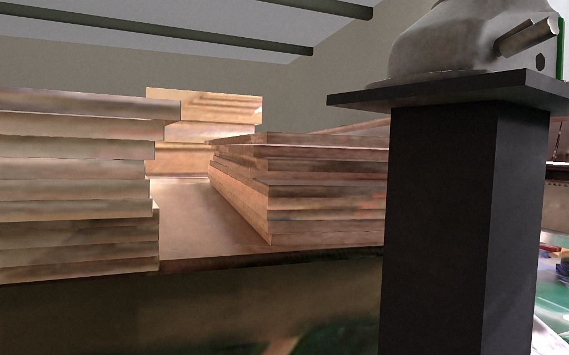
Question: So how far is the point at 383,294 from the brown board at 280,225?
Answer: about 18.1 cm

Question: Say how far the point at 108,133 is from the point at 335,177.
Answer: about 42.8 cm

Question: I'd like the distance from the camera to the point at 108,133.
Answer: about 33.7 cm

